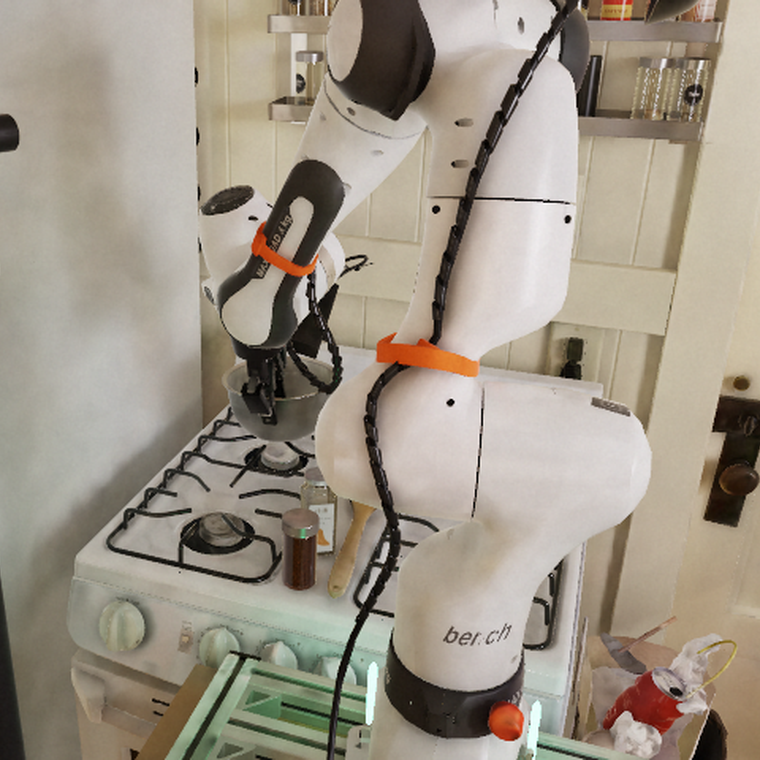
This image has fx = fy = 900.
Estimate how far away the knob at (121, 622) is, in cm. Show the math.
True span ≈ 5.8 cm
Endpoints: (121, 601), (121, 650)
Apparent span = 650 − 601 = 49 px
Depth = focal length × true span ÷ apparent span = 900 × 5.8 ÷ 49 = 106.5 cm
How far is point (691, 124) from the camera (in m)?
1.21
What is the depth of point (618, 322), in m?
1.41
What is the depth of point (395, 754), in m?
0.75
